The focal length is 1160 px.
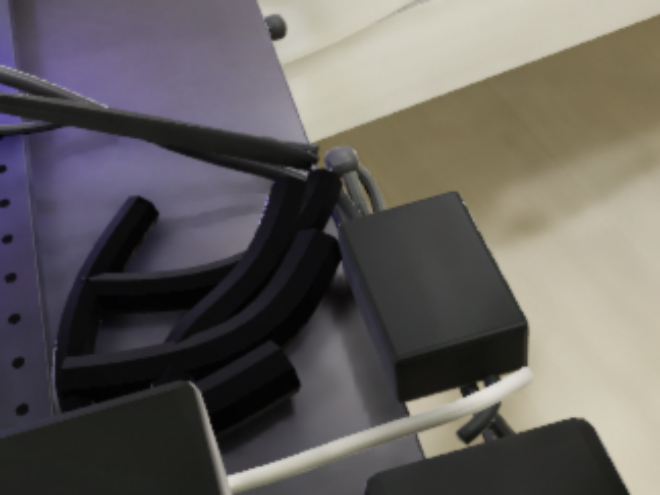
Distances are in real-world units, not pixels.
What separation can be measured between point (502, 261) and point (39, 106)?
107.0 centimetres

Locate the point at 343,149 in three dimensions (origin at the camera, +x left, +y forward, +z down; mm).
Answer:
(-6, 562, -47)

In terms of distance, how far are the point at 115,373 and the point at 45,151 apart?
6.91 inches

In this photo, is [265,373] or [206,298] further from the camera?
[206,298]

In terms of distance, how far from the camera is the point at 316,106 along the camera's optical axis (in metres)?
1.268

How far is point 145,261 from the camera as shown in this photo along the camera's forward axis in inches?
21.00

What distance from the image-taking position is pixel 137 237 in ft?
1.732

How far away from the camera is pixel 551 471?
1.364ft

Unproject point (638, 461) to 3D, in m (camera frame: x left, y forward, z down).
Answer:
(-0.331, 1.292, 0.231)

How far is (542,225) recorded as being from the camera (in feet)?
5.043

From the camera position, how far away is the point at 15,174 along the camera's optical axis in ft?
1.851

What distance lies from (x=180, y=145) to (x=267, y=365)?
0.386ft

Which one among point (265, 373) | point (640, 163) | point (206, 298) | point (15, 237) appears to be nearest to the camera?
point (265, 373)

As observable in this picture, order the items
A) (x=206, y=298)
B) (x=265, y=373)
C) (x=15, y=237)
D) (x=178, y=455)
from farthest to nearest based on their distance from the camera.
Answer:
(x=15, y=237) → (x=206, y=298) → (x=265, y=373) → (x=178, y=455)

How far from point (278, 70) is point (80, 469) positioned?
30.9cm

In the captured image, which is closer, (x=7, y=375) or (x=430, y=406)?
(x=7, y=375)

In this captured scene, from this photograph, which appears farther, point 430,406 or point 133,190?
point 430,406

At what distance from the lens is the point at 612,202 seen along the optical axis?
1.551 metres

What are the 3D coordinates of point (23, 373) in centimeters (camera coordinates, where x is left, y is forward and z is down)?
(12.9, 48.1, 5.4)

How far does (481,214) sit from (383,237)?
1.089m

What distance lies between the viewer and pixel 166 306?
19.68 inches

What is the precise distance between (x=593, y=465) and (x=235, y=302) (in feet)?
0.514

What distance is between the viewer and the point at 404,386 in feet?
1.493
